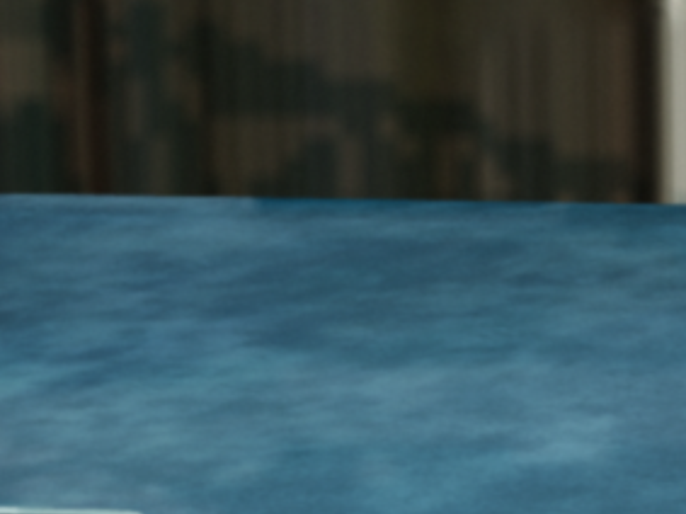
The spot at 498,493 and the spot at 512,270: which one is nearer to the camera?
The spot at 498,493.
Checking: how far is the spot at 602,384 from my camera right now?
About 43.9 in.
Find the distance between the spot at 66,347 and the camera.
About 46.1 in.
